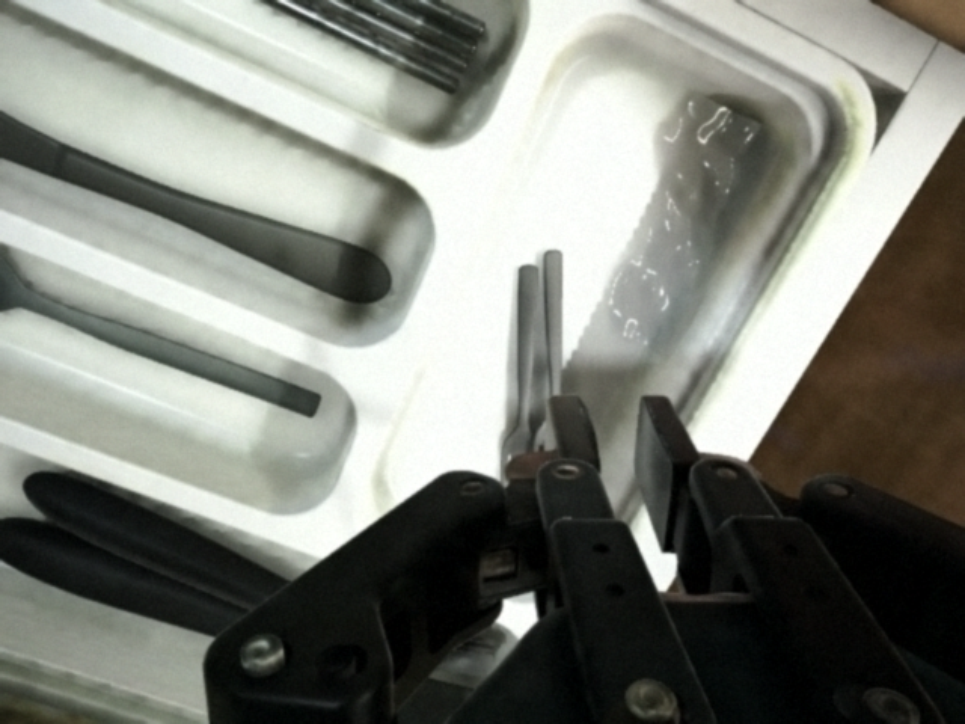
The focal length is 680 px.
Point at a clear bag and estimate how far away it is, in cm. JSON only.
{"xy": [712, 139], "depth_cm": 22.7}
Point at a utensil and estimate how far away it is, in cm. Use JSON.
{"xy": [379, 8], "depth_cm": 21.0}
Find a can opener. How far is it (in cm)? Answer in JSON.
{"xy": [184, 566], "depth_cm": 24.9}
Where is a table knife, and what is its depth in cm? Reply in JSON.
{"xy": [314, 254], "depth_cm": 23.3}
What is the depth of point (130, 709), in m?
0.251
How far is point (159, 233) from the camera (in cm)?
23.1
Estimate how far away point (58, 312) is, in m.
0.236
